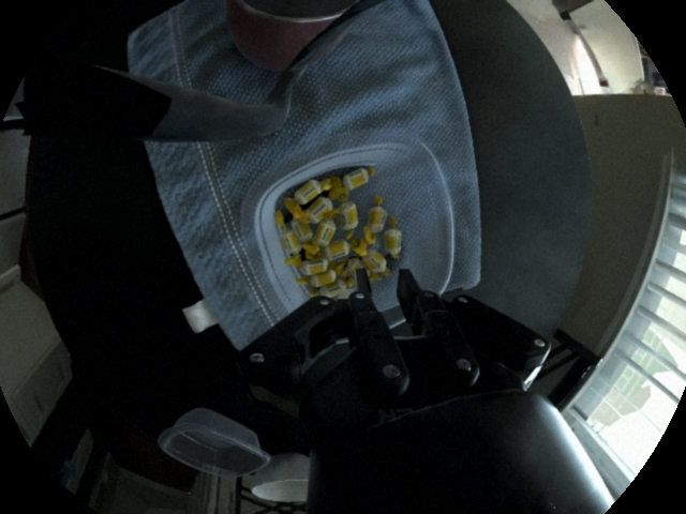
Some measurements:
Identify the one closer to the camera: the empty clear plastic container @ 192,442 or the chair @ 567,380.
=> Depth-wise, of the empty clear plastic container @ 192,442 and the chair @ 567,380, the nearer is the empty clear plastic container.
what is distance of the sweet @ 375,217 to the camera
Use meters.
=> The camera sees the sweet @ 375,217 at a depth of 0.237 m.
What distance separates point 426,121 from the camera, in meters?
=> From the viewpoint of this photo, point 426,121 is 0.227 m away.
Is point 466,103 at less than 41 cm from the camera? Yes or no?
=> yes
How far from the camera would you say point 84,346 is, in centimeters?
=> From the lens, point 84,346 is about 23.4 cm away.
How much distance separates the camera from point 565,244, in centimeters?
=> The depth of point 565,244 is 35.4 cm.
